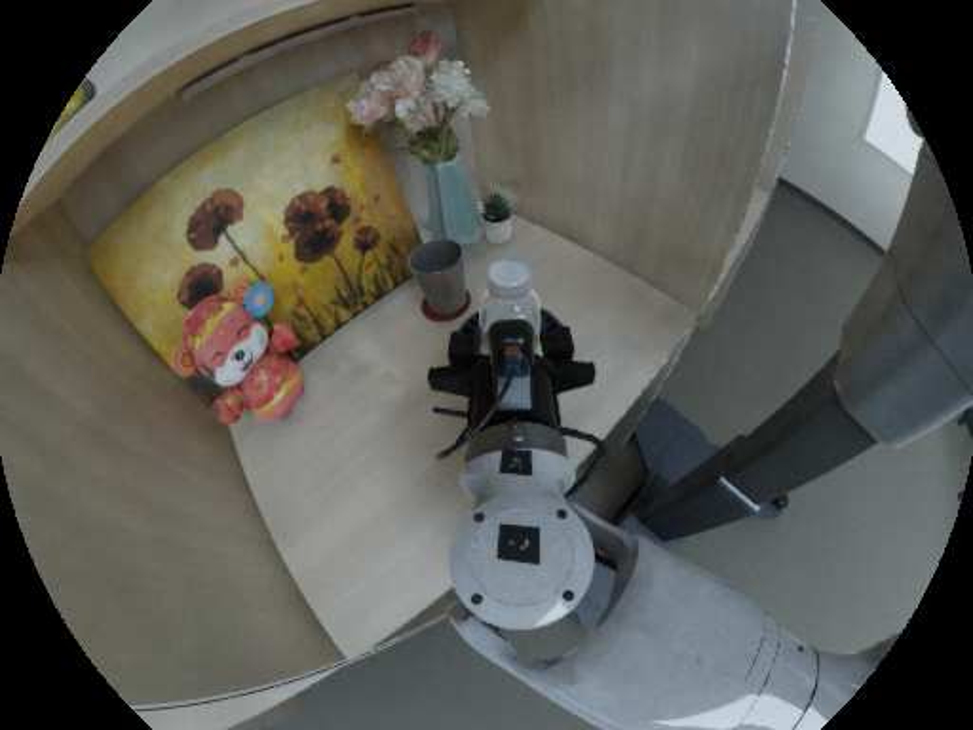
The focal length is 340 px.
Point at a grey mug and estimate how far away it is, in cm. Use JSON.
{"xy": [439, 257], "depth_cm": 55.2}
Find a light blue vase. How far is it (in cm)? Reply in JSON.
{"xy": [443, 206], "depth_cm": 55.4}
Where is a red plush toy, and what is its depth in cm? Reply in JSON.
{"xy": [244, 365], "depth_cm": 39.2}
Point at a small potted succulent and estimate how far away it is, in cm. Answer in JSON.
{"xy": [498, 210], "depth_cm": 60.5}
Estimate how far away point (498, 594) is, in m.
0.138
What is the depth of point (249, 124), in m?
0.316
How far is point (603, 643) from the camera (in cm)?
11.6
